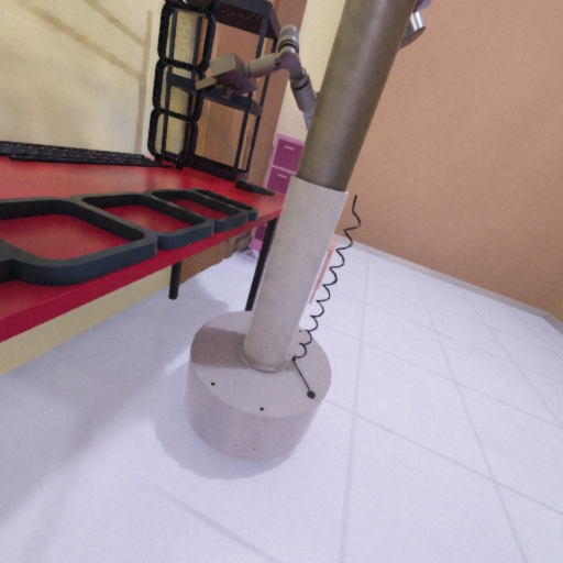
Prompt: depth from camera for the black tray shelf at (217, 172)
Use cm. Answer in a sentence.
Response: From the look of it, the black tray shelf at (217, 172) is 114.3 cm from the camera.

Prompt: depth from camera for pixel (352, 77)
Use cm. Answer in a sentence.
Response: From the look of it, pixel (352, 77) is 55.4 cm from the camera.

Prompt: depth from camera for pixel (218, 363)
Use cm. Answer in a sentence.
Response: From the look of it, pixel (218, 363) is 86.8 cm from the camera.

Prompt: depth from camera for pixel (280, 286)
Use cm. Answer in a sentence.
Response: From the look of it, pixel (280, 286) is 76.6 cm from the camera.

